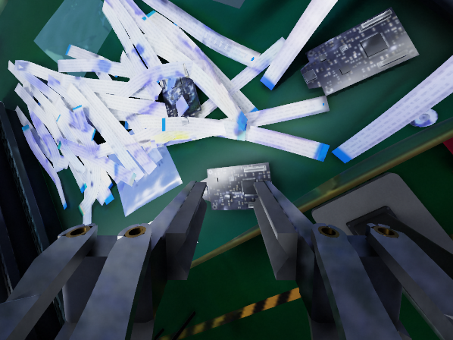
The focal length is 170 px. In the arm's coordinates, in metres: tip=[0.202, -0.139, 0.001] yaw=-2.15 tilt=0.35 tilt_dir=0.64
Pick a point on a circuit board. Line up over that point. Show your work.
Circuit board: pixel (378, 45)
Spot straight below the gripper: (242, 184)
Error right in the picture ≈ 0.105 m
Error up in the picture ≈ 0.110 m
Picture right, in the arm's axes = (cos(yaw), sin(yaw)) = (cos(-2.15), sin(-2.15)) = (-0.547, -0.837)
Picture up, in the arm's axes = (-sin(yaw), cos(yaw)) = (0.837, -0.547)
Move = error right * picture right + error up * picture up = 0.105 * (-0.547, -0.837) + 0.110 * (0.837, -0.547) = (0.035, -0.148) m
Goal = tip + move = (0.202, -0.139) + (0.035, -0.148) = (0.237, -0.287) m
Length of the move = sqrt(0.035^2 + (-0.148)^2) = 0.152 m
Already lined up (within 0.02 m)? 0.152 >= 0.02, so no
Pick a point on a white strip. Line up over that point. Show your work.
White strip: pixel (297, 144)
Spot straight below the gripper: (242, 184)
Error right in the picture ≈ 0.049 m
Error up in the picture ≈ 0.038 m
Picture right, in the arm's axes = (cos(yaw), sin(yaw)) = (cos(-2.15), sin(-2.15)) = (-0.547, -0.837)
Picture up, in the arm's axes = (-sin(yaw), cos(yaw)) = (0.837, -0.547)
Move = error right * picture right + error up * picture up = 0.049 * (-0.547, -0.837) + 0.038 * (0.837, -0.547) = (0.005, -0.062) m
Goal = tip + move = (0.202, -0.139) + (0.005, -0.062) = (0.207, -0.201) m
Length of the move = sqrt(0.005^2 + (-0.062)^2) = 0.062 m
Already lined up (within 0.02 m)? 0.062 >= 0.02, so no
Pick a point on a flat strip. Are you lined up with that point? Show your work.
Flat strip: pixel (279, 115)
Spot straight below the gripper: (242, 184)
Error right in the picture ≈ 0.034 m
Error up in the picture ≈ 0.064 m
Picture right, in the arm's axes = (cos(yaw), sin(yaw)) = (cos(-2.15), sin(-2.15)) = (-0.547, -0.837)
Picture up, in the arm's axes = (-sin(yaw), cos(yaw)) = (0.837, -0.547)
Move = error right * picture right + error up * picture up = 0.034 * (-0.547, -0.837) + 0.064 * (0.837, -0.547) = (0.035, -0.063) m
Goal = tip + move = (0.202, -0.139) + (0.035, -0.063) = (0.237, -0.202) m
Length of the move = sqrt(0.035^2 + (-0.063)^2) = 0.072 m
Lined up (within 0.02 m)? 0.072 >= 0.02, so no
